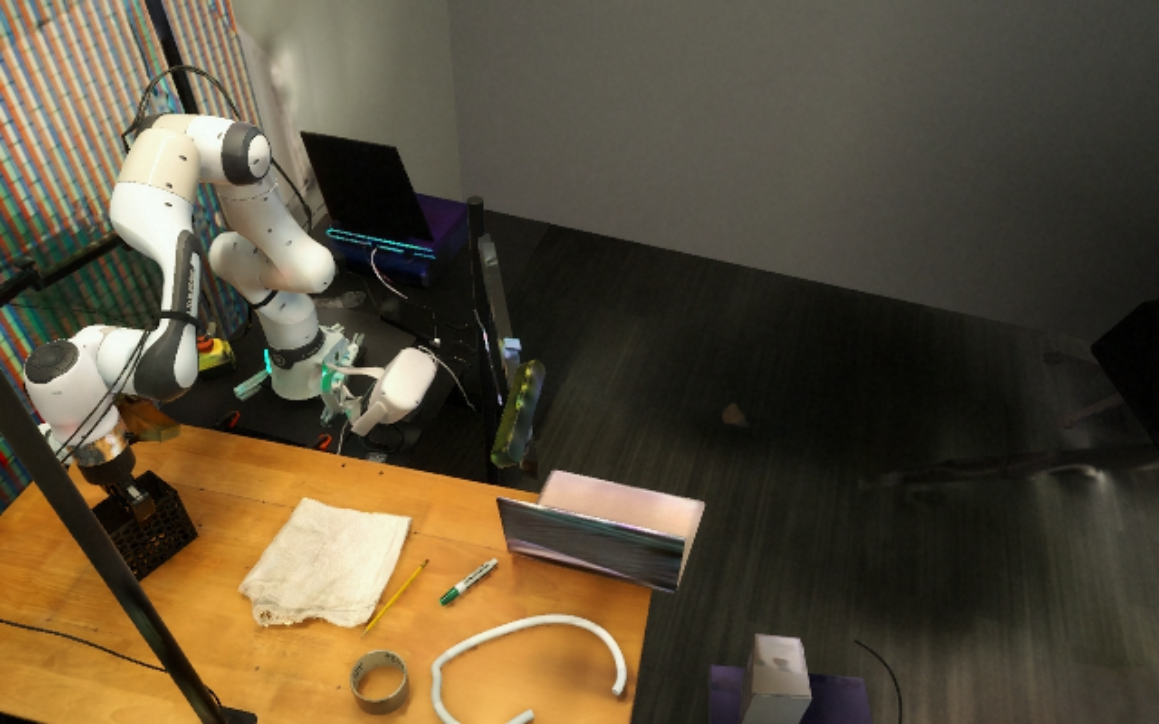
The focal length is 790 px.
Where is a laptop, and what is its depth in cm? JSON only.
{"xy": [631, 554], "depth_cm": 129.8}
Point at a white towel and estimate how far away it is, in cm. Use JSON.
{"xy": [330, 552], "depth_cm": 140.5}
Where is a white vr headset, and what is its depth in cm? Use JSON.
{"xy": [397, 391], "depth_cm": 161.0}
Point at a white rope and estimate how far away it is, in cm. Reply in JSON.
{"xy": [573, 621], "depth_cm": 132.7}
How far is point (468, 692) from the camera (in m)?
1.245
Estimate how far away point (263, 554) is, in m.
1.396
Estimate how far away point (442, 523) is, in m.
1.480
